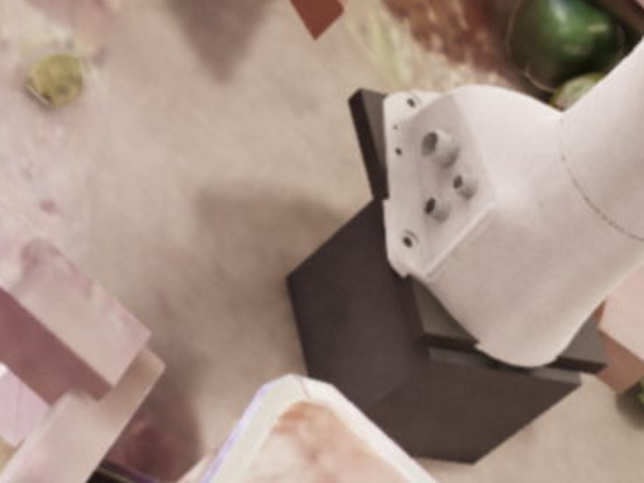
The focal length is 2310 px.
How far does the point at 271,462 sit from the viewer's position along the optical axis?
4.189ft

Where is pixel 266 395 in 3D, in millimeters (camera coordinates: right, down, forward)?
(-29, 81, 1217)

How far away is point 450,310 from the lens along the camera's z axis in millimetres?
1576

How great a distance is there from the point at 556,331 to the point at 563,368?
2.48 inches

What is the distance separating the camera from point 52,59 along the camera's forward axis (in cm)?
167.6

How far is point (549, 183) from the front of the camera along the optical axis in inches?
59.87

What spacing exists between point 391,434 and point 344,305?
0.322ft

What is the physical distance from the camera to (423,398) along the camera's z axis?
5.296 ft

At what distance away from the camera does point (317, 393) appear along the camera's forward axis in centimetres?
124.1

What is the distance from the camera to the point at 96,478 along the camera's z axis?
58.58 inches

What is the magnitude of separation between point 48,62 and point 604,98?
1.383 ft

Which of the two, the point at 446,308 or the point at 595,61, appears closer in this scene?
the point at 446,308

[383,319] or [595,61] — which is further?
[595,61]

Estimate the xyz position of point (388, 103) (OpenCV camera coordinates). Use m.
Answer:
(0.047, -0.099, 1.658)

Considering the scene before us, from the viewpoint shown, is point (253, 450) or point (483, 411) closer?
point (253, 450)

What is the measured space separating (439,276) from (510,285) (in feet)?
0.162

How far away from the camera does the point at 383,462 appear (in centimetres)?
124.6
